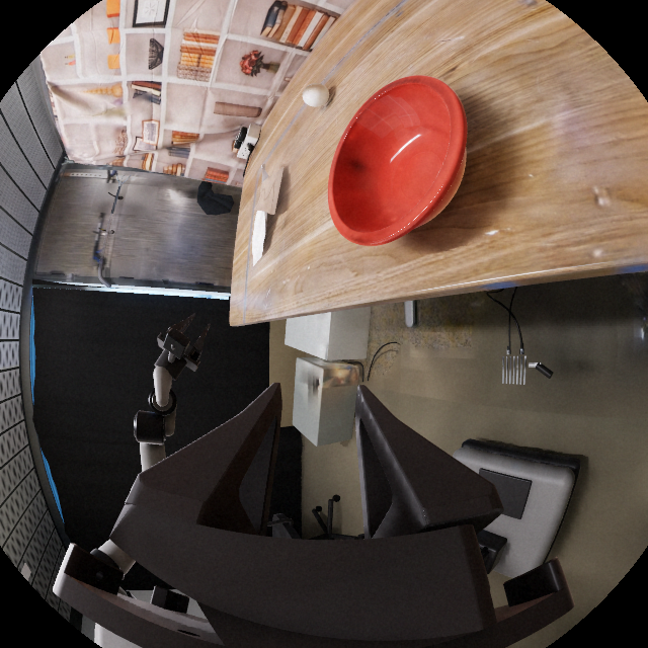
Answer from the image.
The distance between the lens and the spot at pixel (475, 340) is 39.2 in.
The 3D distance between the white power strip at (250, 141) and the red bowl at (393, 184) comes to 32.7 in.
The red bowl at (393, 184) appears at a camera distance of 9.4 in.
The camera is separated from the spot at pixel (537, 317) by 30.1 in.
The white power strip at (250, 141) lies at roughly 31.3 in from the camera.
